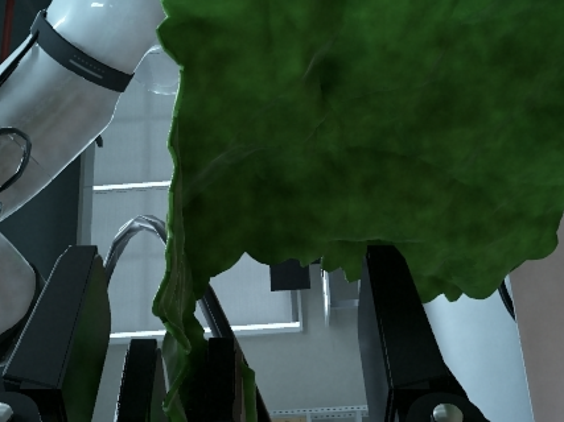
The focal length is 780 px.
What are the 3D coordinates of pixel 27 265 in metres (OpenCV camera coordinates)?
(-0.228, 0.049, 0.694)

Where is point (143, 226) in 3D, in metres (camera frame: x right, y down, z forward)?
(-0.043, 0.005, 0.240)

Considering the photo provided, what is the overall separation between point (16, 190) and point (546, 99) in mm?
609

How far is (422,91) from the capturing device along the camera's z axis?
0.543ft

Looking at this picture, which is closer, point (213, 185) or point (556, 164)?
point (213, 185)

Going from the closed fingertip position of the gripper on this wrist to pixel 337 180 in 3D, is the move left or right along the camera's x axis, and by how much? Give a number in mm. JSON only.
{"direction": "right", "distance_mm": 22}

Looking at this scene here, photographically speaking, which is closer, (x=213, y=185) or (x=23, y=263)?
(x=213, y=185)

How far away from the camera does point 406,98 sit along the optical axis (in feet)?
0.538

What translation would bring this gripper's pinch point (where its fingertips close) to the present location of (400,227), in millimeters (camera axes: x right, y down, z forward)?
(38, -10, 20)

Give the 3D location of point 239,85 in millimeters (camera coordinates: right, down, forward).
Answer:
(-8, -23, 143)

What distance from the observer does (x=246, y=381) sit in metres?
0.166

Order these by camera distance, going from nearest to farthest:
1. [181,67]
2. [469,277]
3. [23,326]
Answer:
[181,67] → [469,277] → [23,326]

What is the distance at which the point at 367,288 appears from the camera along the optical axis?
15.0cm

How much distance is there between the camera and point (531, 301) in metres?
0.780

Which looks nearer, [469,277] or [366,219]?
[366,219]

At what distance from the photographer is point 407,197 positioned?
0.180 m

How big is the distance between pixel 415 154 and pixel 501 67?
0.026 metres

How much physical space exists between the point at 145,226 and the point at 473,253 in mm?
98

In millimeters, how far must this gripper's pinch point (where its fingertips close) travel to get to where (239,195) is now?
17

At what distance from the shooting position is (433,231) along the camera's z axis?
189 mm

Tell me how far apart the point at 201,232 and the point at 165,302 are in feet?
0.089

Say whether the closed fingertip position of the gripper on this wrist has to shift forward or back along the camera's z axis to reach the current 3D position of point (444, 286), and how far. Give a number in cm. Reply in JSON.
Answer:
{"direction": "forward", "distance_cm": 4.2}

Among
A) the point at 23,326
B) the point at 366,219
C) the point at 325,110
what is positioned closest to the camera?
the point at 325,110

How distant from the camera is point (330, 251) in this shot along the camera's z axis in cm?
18.2

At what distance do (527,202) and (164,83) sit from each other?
0.670 metres

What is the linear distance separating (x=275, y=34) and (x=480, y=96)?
0.055 metres

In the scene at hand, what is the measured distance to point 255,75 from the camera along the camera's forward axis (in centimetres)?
14.3
